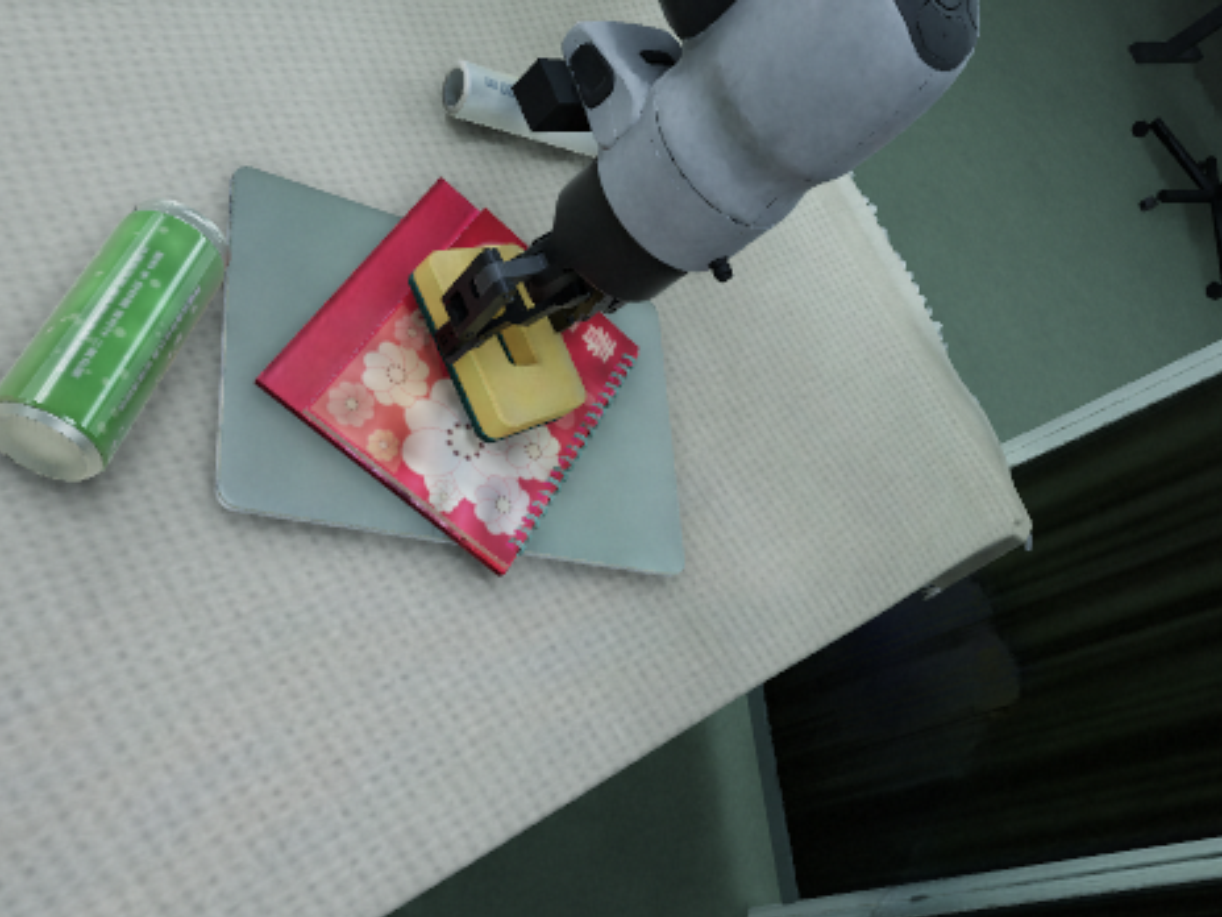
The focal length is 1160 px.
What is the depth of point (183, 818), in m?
0.535
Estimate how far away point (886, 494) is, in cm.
97.3
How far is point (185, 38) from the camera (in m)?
0.696
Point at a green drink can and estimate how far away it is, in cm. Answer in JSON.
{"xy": [96, 359], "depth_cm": 52.9}
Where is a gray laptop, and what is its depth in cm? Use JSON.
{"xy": [288, 235], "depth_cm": 67.2}
